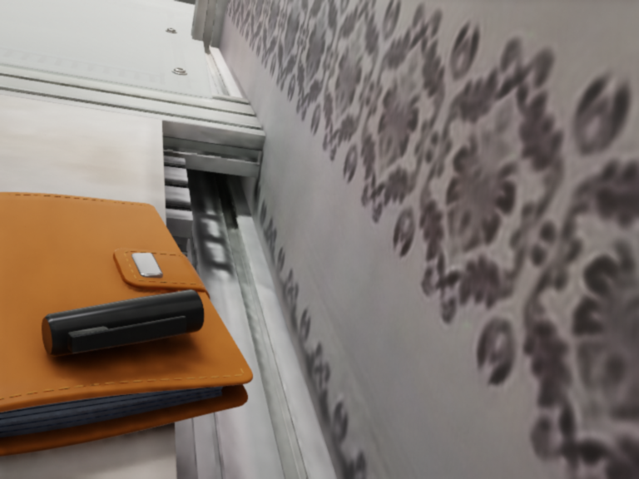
How much distance separates the camera from point x=586, y=341?

About 11.4 centimetres

Who is nearer to the camera, point x=65, y=335 or point x=451, y=97?

Point x=65, y=335

which is nearer, point x=201, y=367 or point x=364, y=150

Point x=201, y=367

Compute the depth of point x=598, y=269 in camera coordinates.

About 11.3 centimetres

Point x=552, y=371 — depth?

About 12.2 centimetres

